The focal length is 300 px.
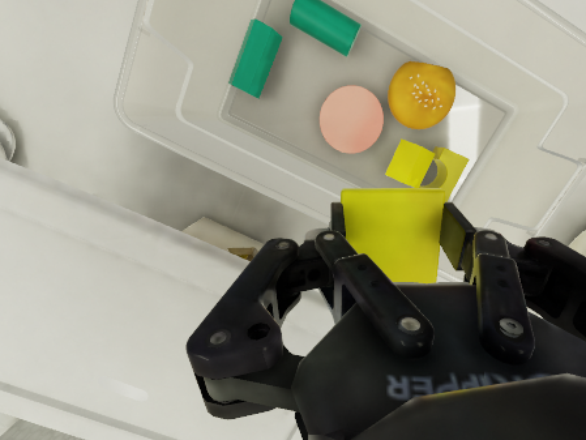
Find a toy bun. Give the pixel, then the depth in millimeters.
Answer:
(415, 88), 278 millimeters

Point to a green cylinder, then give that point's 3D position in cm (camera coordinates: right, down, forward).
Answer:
[342, 34], at (4.8, -16.6, 26.8)

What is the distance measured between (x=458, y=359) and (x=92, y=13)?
0.417 meters

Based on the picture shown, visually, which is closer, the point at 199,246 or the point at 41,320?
the point at 199,246

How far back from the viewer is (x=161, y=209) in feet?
1.227

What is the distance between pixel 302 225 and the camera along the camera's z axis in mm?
356

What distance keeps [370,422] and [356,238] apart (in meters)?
0.109

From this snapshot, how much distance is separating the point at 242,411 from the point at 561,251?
0.404ft

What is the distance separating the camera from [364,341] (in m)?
0.076

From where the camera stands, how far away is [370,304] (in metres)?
0.080

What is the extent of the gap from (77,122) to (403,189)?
36.0 cm

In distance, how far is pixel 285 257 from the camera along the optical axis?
11.2cm

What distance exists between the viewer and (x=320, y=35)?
277 mm

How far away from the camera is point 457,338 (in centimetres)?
7.3

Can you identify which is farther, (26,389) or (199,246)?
(26,389)

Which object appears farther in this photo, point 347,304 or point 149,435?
point 149,435

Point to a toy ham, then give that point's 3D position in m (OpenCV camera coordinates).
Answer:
[346,109], at (0.058, -0.112, 0.300)

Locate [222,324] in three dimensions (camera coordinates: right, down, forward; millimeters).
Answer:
(-18, 28, 84)

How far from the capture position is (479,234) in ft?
0.375

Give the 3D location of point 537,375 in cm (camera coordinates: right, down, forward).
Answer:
(5.7, 3.6, 6.1)
